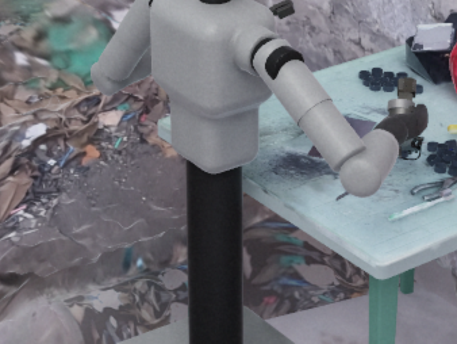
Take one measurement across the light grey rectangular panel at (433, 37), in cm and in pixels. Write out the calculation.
Real size ≈ 9.7 cm
Endpoints: (413, 37), (450, 37)
Size in pixels = 450 - 413 = 37 px
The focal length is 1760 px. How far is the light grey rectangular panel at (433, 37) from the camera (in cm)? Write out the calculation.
Distance = focal length · real size / size in pixels = 1760 · 9.7 / 37 = 461.4 cm
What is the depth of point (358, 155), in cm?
355.3
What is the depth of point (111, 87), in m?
4.20
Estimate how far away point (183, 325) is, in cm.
436.7
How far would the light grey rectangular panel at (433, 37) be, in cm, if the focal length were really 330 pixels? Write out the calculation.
Distance = focal length · real size / size in pixels = 330 · 9.7 / 37 = 86.5 cm
